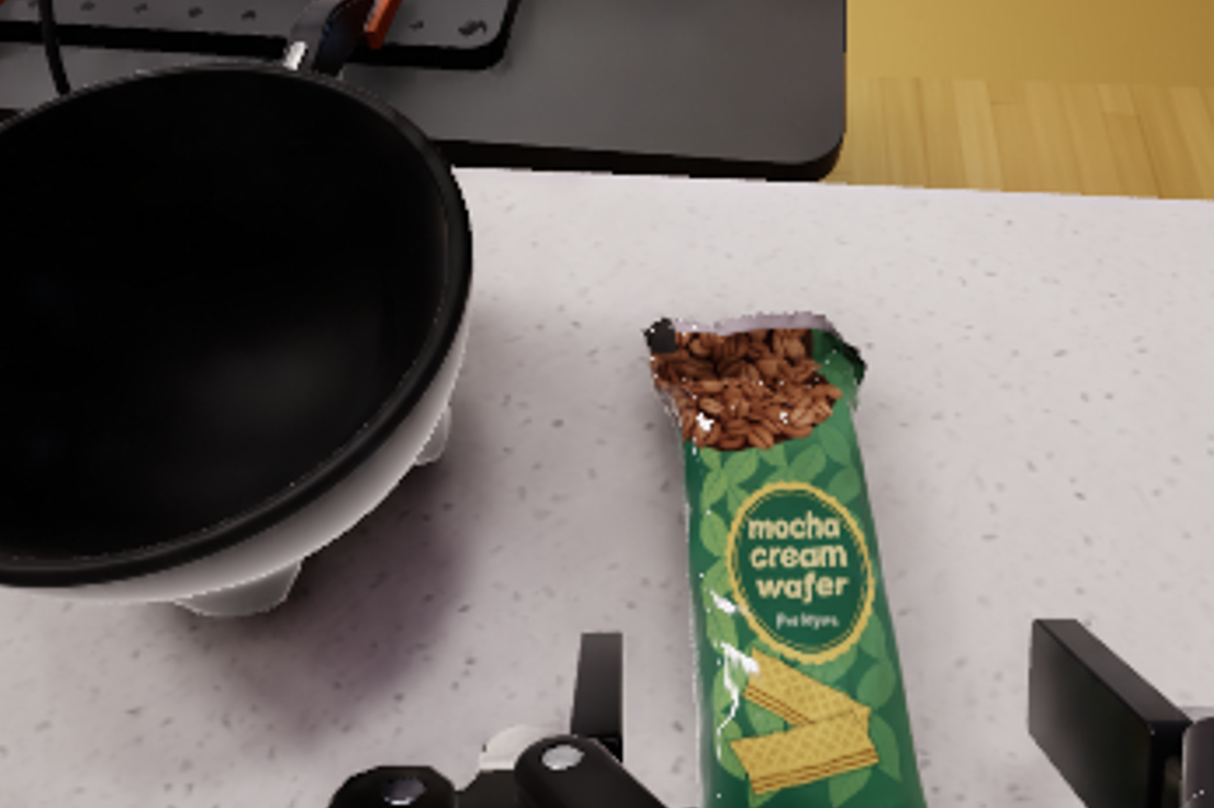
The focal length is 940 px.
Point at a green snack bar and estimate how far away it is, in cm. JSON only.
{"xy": [823, 799], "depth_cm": 16.1}
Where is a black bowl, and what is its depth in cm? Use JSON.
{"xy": [264, 341], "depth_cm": 23.2}
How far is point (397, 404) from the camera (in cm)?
15.9
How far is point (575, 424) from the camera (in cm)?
22.9
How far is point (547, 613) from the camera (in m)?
0.20
